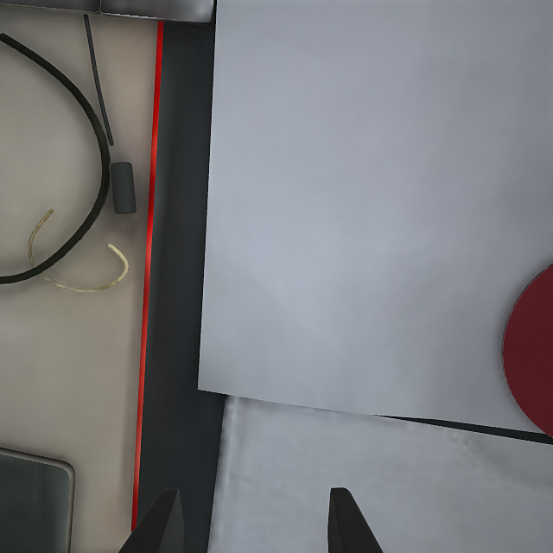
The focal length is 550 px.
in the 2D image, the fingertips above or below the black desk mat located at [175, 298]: below
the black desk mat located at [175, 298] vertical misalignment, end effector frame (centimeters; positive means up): -4.1
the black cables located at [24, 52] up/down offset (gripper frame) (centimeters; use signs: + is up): 5.6
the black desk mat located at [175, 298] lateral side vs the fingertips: left
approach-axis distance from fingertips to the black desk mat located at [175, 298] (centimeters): 13.9
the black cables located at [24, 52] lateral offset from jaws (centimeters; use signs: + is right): -10.6
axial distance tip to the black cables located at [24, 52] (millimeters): 186
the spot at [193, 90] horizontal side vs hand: left
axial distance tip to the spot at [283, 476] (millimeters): 101
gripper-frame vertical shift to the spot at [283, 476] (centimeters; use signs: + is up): -11.3
